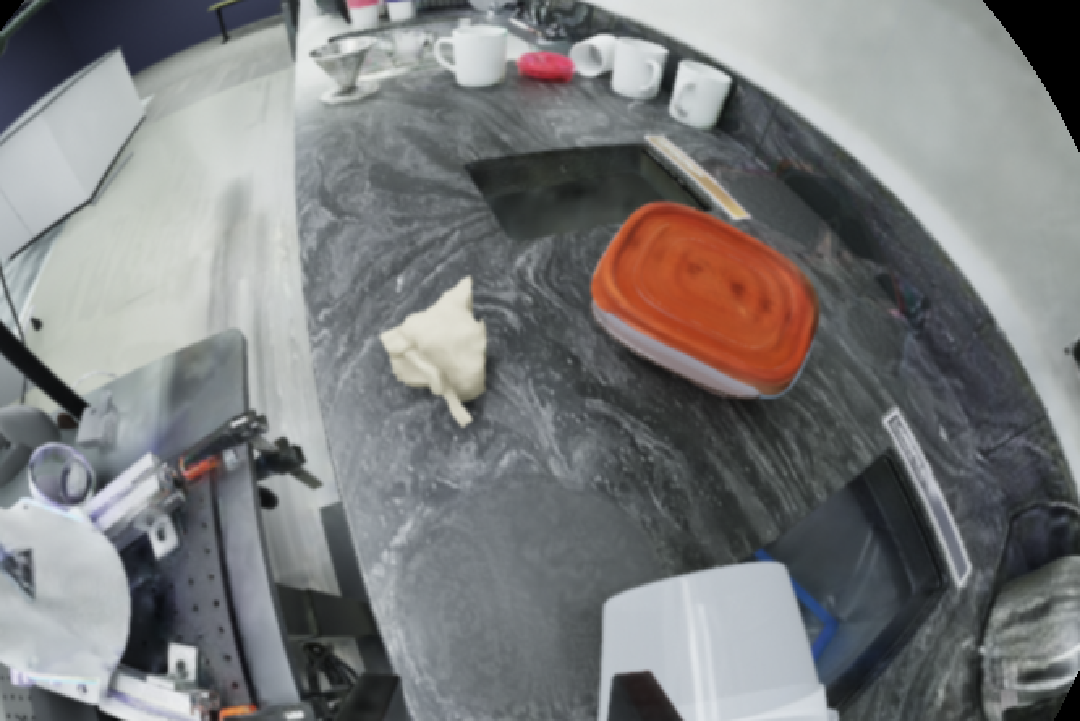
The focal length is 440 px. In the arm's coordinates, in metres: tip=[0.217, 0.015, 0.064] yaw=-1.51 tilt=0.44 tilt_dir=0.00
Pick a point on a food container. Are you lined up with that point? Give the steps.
Food container: pixel (732, 389)
Spot straight below the gripper: (495, 653)
Error right in the image ~ 0.142 m
Error up in the image ~ 0.142 m
Image right, in the arm's axes = (cos(yaw), sin(yaw)) = (cos(-1.51), sin(-1.51)) = (0.061, -0.998)
Image up, in the arm's axes = (-sin(yaw), cos(yaw)) = (0.998, 0.061)
Move = error right * image right + error up * image up = 0.142 * (0.061, -0.998) + 0.142 * (0.998, 0.061) = (0.150, -0.133) m
Goal = tip + move = (0.217, 0.015) + (0.150, -0.133) = (0.367, -0.118) m
Distance to move = sqrt(0.150**2 + (-0.133)**2) = 0.200 m
Lined up (within 0.02 m)? 0.200 >= 0.02, so no
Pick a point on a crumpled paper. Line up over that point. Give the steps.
Crumpled paper: pixel (434, 336)
Spot straight below the gripper: (495, 653)
Error right in the image ~ -0.039 m
Error up in the image ~ 0.180 m
Image right, in the arm's axes = (cos(yaw), sin(yaw)) = (cos(-1.51), sin(-1.51)) = (0.061, -0.998)
Image up, in the arm's axes = (-sin(yaw), cos(yaw)) = (0.998, 0.061)
Move = error right * image right + error up * image up = -0.039 * (0.061, -0.998) + 0.180 * (0.998, 0.061) = (0.177, 0.050) m
Goal = tip + move = (0.217, 0.015) + (0.177, 0.050) = (0.394, 0.065) m
Distance to move = sqrt(0.177**2 + 0.050**2) = 0.184 m
Lined up before the move (within 0.02 m)? 0.184 >= 0.02, so no
